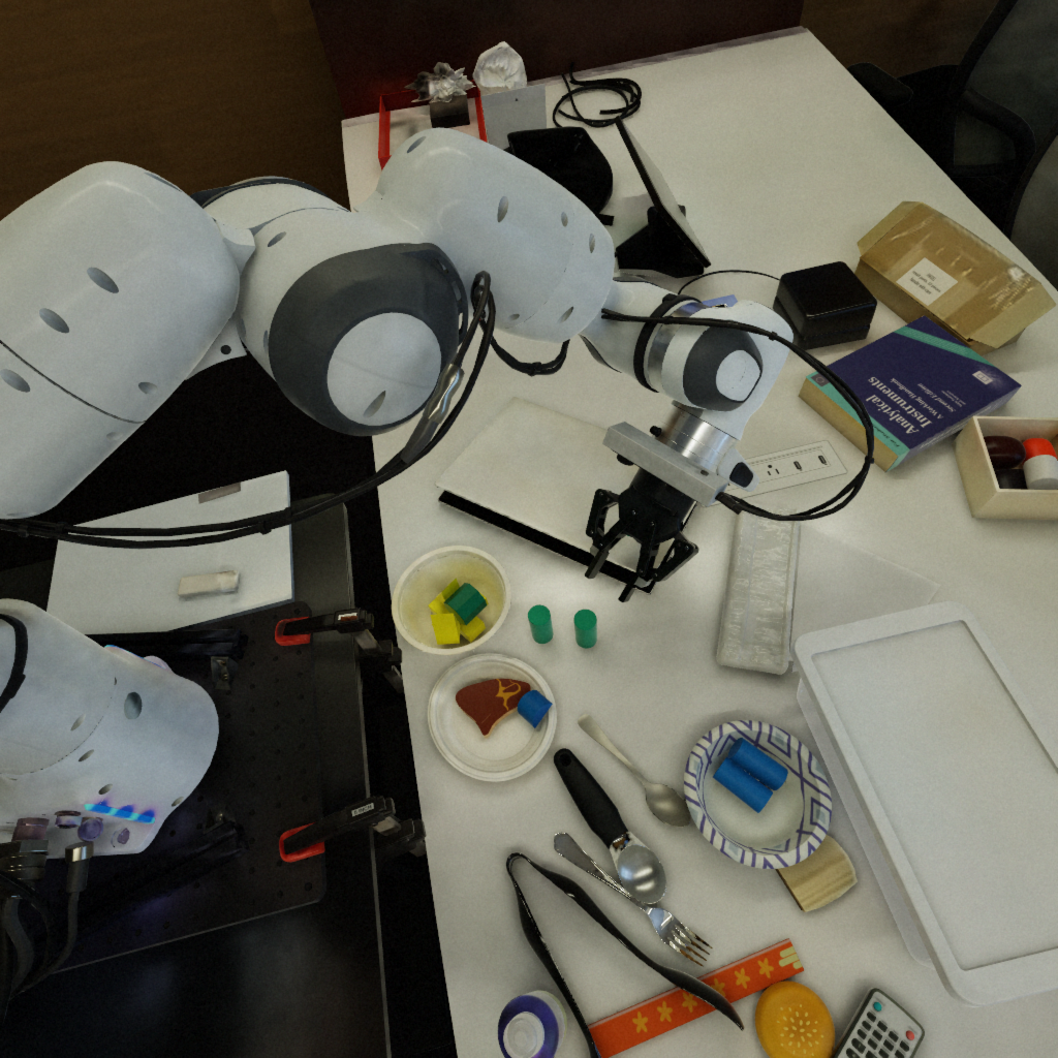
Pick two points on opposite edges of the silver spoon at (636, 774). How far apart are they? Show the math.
True size ≈ 16.7 cm
Edge pixels: (579, 717), (687, 825)
Apparent size = sqrt((687 - 579)^2 + (825 - 717)^2) = 153 px
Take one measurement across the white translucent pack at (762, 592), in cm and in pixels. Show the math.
True size ≈ 8.2 cm
Edge pixels: (725, 587), (792, 596)
Apparent size = sqrt((792 - 725)^2 + (596 - 587)^2) = 68 px
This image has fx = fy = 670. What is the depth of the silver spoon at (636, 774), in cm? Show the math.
Depth = focal length * true size / apparent size = 670 * 16.7 / 153 = 73.1 cm
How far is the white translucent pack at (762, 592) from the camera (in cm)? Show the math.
Depth = focal length * true size / apparent size = 670 * 8.2 / 68 = 80.8 cm
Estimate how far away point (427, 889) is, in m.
1.310
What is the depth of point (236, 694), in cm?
69.8
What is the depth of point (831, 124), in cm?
147.2
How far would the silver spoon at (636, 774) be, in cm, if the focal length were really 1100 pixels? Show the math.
Depth = focal length * true size / apparent size = 1100 * 16.7 / 153 = 120.1 cm
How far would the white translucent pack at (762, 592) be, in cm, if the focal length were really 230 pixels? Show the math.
Depth = focal length * true size / apparent size = 230 * 8.2 / 68 = 27.7 cm
